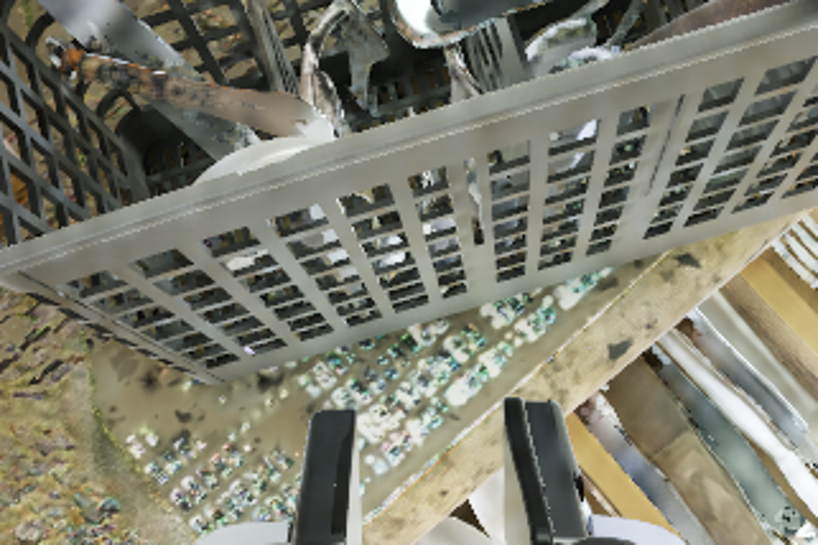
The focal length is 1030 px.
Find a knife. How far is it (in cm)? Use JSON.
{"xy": [707, 490], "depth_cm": 38.8}
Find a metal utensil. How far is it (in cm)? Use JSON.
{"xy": [437, 14], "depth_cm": 21.2}
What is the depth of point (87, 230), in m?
0.18
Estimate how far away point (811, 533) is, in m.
0.39
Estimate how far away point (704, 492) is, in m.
0.39
